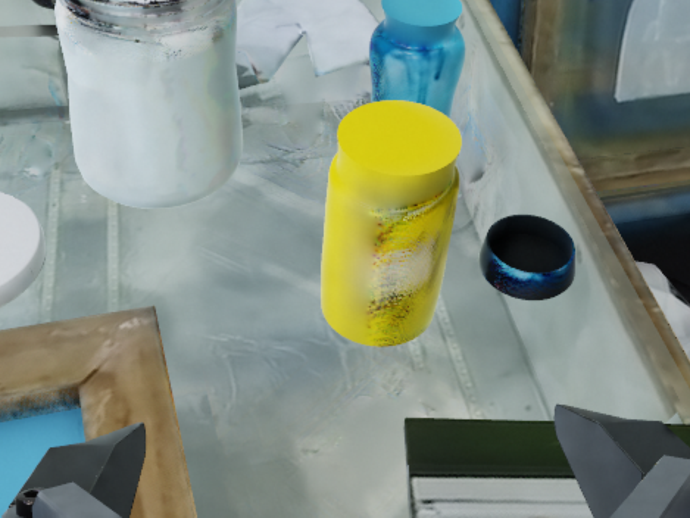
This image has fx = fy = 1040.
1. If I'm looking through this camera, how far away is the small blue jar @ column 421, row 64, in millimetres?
approximately 567 millimetres
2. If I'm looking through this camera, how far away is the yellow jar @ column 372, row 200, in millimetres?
approximately 441 millimetres
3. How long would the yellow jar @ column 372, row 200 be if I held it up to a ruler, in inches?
approximately 4.6 inches
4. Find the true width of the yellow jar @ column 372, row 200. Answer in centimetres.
approximately 5.7 centimetres
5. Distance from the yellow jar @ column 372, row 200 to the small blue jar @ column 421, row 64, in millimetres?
approximately 151 millimetres
